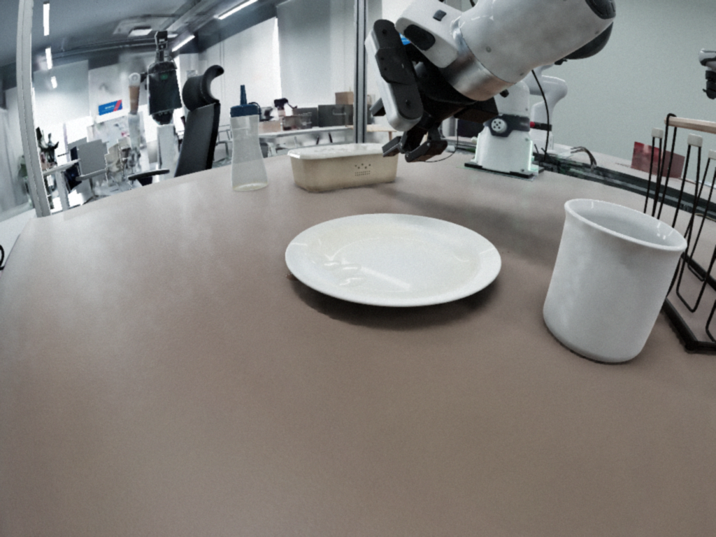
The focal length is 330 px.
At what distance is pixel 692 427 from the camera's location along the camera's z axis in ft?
0.356

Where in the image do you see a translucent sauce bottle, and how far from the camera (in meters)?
(251, 157), 0.562 meters

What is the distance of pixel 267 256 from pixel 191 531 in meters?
0.258

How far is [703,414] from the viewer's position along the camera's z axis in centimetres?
11.2

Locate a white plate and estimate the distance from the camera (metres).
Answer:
(377,251), 0.312 metres

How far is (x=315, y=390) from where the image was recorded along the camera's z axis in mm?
169

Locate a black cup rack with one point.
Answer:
(691, 321)

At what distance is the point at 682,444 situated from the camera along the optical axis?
4.02 inches

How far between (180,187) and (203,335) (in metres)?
0.586

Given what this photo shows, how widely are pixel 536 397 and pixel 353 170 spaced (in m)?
0.480

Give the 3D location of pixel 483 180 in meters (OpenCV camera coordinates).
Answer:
(0.263, -0.184, 0.652)

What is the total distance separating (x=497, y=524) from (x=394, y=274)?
0.201 metres

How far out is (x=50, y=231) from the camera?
0.454 m

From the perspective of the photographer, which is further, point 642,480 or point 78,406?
point 78,406

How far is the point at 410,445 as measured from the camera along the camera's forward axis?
137 millimetres

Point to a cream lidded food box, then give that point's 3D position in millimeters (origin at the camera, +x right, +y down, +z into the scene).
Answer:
(328, 177), at (-48, -151, 542)

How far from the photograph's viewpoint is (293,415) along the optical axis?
153 millimetres

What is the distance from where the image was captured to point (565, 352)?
7.30 inches

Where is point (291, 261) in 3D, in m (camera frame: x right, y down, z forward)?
(-0.053, -0.005, 0.263)

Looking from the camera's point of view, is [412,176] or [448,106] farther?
[412,176]

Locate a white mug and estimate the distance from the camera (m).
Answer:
(611, 274), 0.152 m

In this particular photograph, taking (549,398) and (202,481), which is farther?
(549,398)
